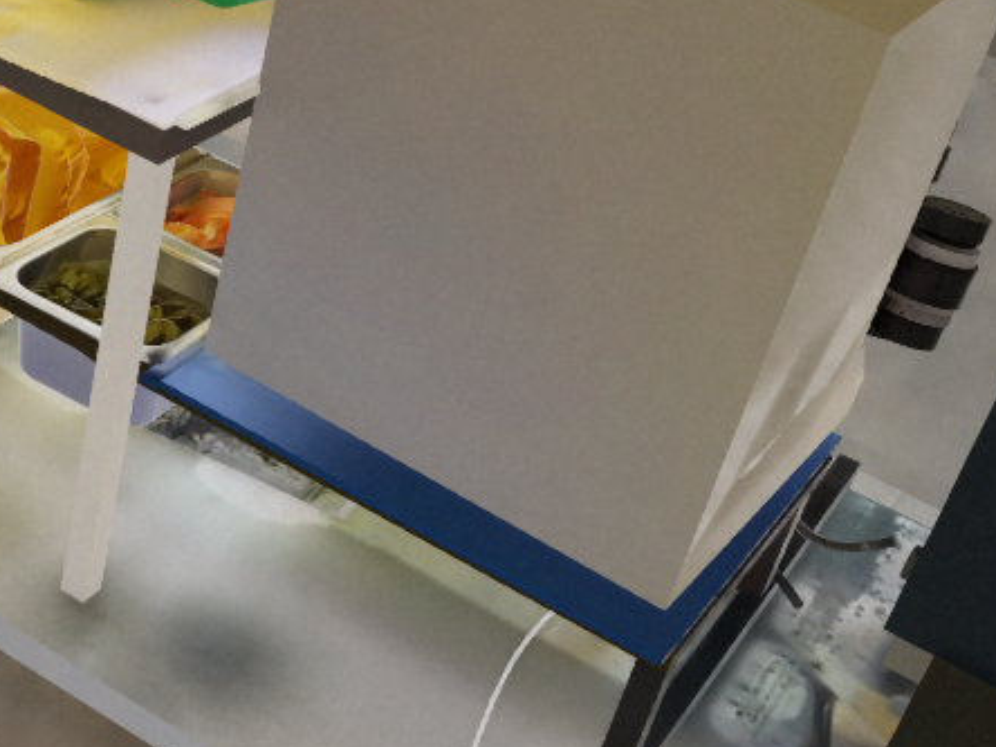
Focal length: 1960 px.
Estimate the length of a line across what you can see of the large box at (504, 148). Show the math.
True span ≈ 51.3 cm
Endpoints: (264, 56), (883, 294)
Span in pixels = √((883 - 264)² + (294 - 56)²) = 663 px
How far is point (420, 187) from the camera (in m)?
1.45
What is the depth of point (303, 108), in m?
1.48
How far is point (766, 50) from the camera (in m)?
1.25
